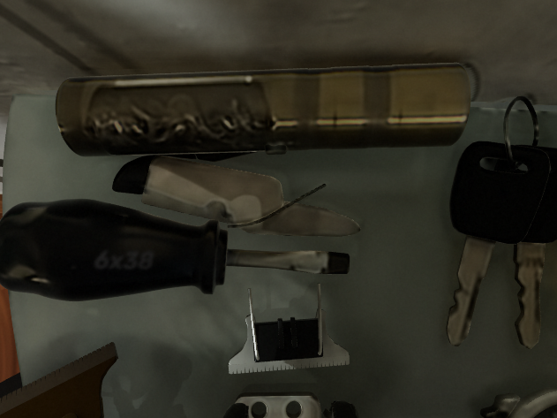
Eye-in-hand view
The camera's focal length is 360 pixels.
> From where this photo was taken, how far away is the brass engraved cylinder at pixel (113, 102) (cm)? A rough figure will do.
Its depth is about 9 centimeters.
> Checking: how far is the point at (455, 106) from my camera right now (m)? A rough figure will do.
I'd estimate 0.09 meters.
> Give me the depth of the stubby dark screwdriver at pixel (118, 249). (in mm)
Depth: 91 millimeters.
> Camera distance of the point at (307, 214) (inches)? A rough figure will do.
The point at (307, 214) sits about 4 inches away.
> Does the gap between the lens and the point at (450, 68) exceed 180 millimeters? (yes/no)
no
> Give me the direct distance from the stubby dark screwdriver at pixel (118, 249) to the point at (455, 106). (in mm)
About 92 millimeters.
